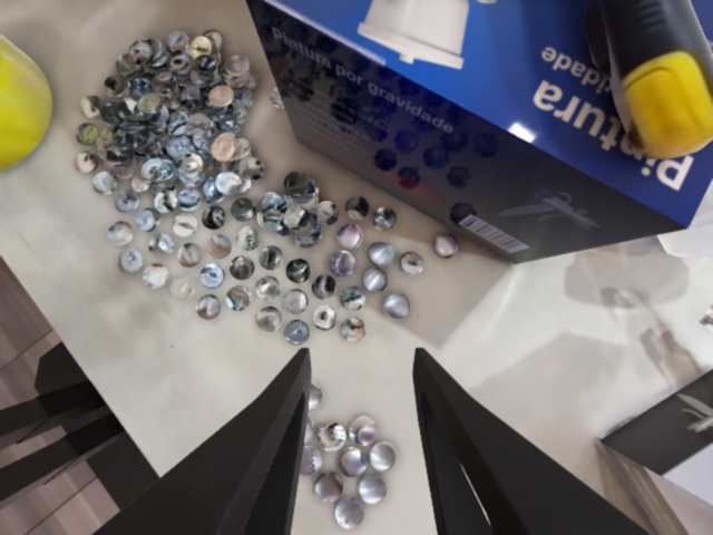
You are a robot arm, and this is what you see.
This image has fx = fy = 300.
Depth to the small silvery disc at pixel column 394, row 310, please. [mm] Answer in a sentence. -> The camera is 238 mm from the small silvery disc at pixel column 394, row 310.
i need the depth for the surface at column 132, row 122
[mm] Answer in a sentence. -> The depth is 254 mm.
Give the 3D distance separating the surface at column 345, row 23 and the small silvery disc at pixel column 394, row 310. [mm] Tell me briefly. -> Straight line: 181 mm.
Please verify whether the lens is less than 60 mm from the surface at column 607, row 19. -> no
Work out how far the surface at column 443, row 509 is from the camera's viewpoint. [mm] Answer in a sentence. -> It's about 81 mm away.
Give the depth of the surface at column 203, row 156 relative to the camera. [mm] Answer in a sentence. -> It's 246 mm away.
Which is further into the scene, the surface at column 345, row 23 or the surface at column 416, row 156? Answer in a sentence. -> The surface at column 416, row 156 is farther.
